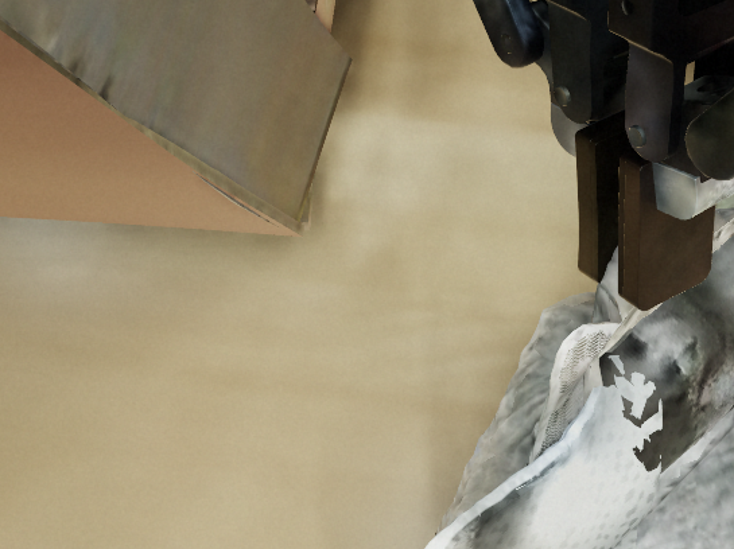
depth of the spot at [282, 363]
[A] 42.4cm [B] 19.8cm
[A] 42.4cm
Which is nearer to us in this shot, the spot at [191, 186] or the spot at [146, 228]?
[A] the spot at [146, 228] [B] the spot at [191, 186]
[B] the spot at [191, 186]
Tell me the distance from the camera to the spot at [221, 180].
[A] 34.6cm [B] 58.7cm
[A] 34.6cm
